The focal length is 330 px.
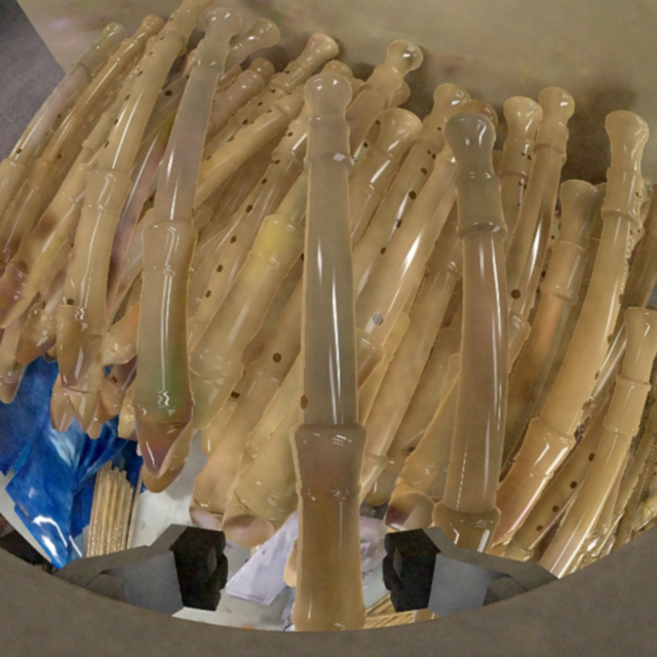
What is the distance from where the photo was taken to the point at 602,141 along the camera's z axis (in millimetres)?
172

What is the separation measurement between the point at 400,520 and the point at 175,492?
303 mm

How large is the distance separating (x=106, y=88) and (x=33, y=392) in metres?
0.398

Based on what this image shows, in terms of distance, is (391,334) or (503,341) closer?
(503,341)

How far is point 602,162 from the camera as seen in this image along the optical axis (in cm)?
19.1

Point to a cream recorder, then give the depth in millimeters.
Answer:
[50,109], 170 millimeters

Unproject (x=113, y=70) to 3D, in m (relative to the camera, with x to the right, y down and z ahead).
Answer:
(-0.208, -0.250, 0.194)

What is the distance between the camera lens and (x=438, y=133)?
181 mm

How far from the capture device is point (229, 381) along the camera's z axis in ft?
0.553

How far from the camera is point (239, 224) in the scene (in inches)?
7.55

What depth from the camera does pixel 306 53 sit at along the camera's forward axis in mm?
215

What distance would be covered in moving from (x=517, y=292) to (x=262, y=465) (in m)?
0.148

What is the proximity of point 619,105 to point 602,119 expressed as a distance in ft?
0.075

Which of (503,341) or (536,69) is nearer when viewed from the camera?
(503,341)

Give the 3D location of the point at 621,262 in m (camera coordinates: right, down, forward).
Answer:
(0.150, -0.034, 0.117)

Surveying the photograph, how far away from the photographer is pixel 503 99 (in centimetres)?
20.0

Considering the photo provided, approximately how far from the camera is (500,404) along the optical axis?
0.372 ft

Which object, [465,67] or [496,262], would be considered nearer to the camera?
[496,262]
